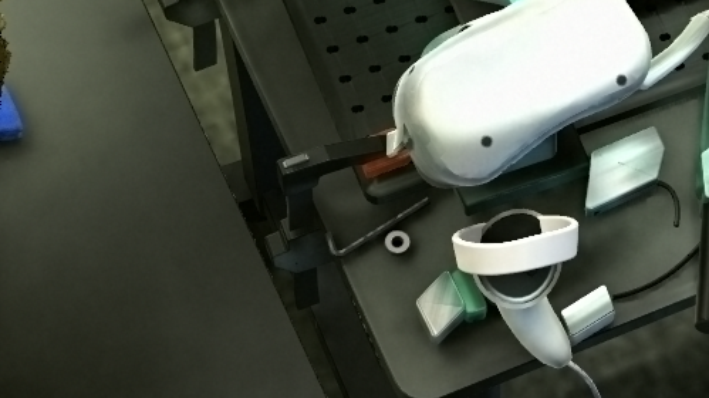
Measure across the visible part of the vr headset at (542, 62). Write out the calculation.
Real size ≈ 19.4 cm
Opposite edges: (386, 153), (632, 10)
Size in the image = √((632 - 386)² + (153 - 10)²) = 285 px
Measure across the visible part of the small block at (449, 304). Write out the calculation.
Real size ≈ 3.6 cm
Opposite edges: (435, 280), (460, 323)
Size in the image = √((460 - 435)² + (323 - 280)²) = 50 px
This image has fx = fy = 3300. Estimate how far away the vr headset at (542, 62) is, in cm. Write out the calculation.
Depth = focal length × real size / size in the image = 3300 × 19.4 / 285 = 224.6 cm
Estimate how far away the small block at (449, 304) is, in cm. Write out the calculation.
Depth = focal length × real size / size in the image = 3300 × 3.6 / 50 = 237.6 cm
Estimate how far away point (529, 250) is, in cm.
219.1
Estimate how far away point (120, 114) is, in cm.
250.1
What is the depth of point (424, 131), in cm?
219.7
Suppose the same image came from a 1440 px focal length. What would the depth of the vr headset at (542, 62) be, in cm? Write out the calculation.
Depth = focal length × real size / size in the image = 1440 × 19.4 / 285 = 98.0 cm
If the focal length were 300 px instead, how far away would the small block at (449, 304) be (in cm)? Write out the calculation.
Depth = focal length × real size / size in the image = 300 × 3.6 / 50 = 21.6 cm
